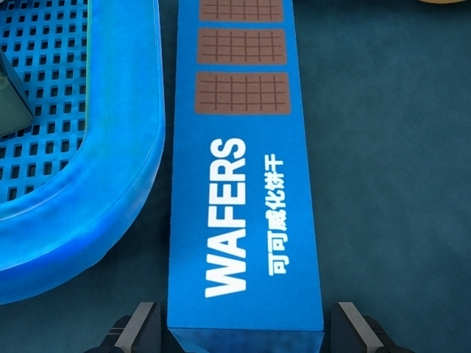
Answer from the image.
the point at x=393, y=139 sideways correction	3 inches right
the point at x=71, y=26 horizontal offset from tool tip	4 inches left
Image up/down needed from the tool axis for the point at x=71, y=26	up
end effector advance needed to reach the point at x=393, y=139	2 inches
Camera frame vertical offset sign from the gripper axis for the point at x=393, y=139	up
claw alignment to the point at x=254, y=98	0 inches right, 3 inches up
